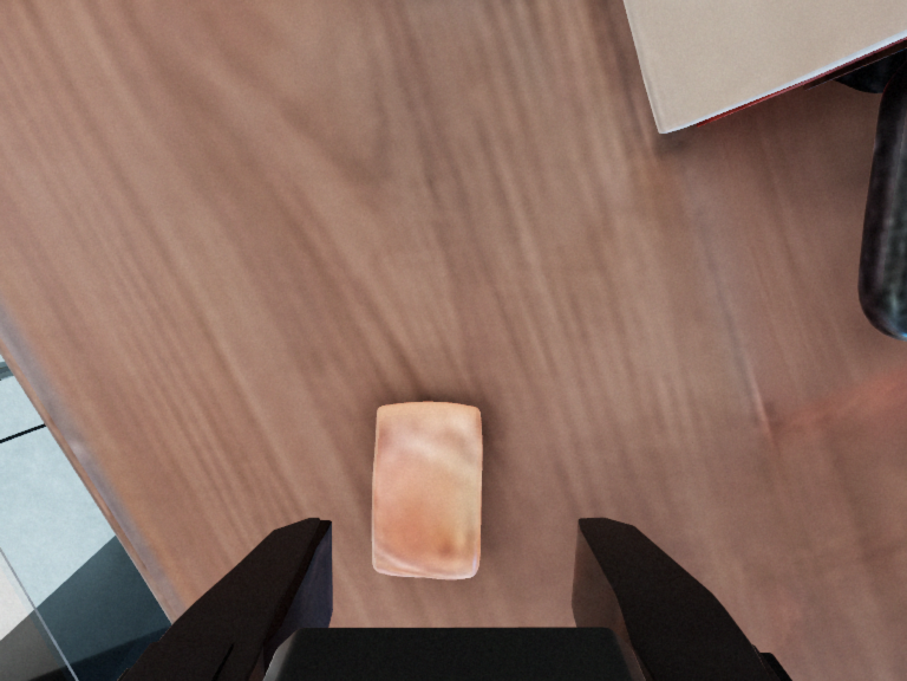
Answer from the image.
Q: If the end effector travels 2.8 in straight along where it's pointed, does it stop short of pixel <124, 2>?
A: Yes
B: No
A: B
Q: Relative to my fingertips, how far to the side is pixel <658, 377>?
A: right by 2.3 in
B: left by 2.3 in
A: A
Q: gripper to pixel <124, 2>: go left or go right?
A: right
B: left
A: B
